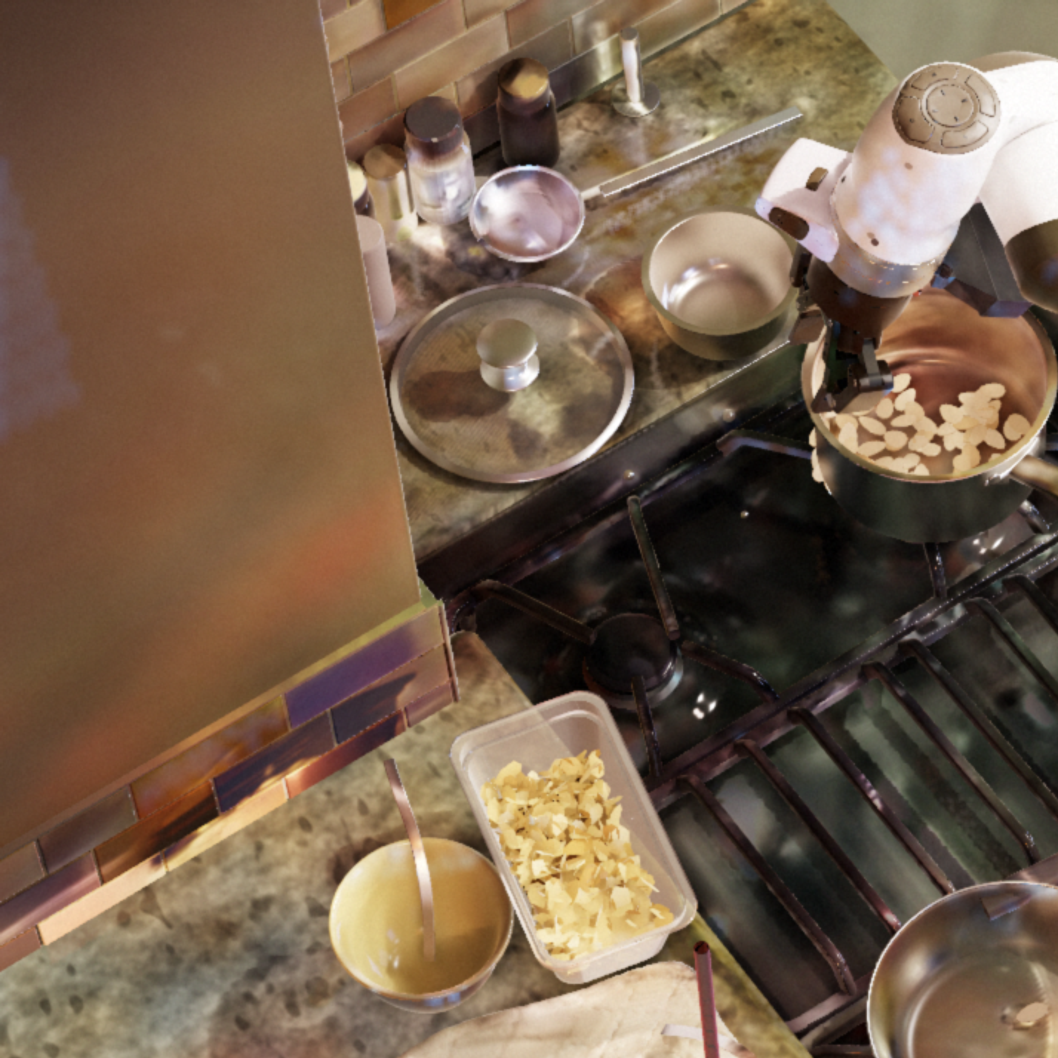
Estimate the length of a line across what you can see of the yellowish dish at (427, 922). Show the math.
Physical span ≈ 11.7 cm
Opposite edges: (339, 960), (464, 844)
Span in pixels = √((464 − 339)² + (960 − 844)²) = 171 px
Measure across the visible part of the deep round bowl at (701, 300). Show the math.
Physical span ≈ 12.3 cm
Opposite edges: (720, 204), (720, 360)
Span in pixels = 360 − 204 = 156 px
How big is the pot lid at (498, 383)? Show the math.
Physical span ≈ 18.6 cm
Opposite edges: (390, 383), (633, 383)
Span in pixels = 633 − 390 = 243 px
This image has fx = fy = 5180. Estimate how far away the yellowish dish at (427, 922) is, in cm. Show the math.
Depth = focal length × physical span ÷ span in pixels = 5180 × 11.7 ÷ 171 = 354.4 cm
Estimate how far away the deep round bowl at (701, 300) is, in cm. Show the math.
Depth = focal length × physical span ÷ span in pixels = 5180 × 12.3 ÷ 156 = 408.4 cm
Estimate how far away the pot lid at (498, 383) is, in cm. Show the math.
Depth = focal length × physical span ÷ span in pixels = 5180 × 18.6 ÷ 243 = 396.5 cm
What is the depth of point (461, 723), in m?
3.598
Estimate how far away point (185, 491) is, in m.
3.241
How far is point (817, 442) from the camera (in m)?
3.802
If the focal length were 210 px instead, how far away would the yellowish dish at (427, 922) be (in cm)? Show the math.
Depth = focal length × physical span ÷ span in pixels = 210 × 11.7 ÷ 171 = 14.4 cm
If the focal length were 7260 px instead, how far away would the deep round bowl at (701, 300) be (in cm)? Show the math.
Depth = focal length × physical span ÷ span in pixels = 7260 × 12.3 ÷ 156 = 572.4 cm
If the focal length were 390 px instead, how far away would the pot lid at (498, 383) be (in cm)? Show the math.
Depth = focal length × physical span ÷ span in pixels = 390 × 18.6 ÷ 243 = 29.9 cm
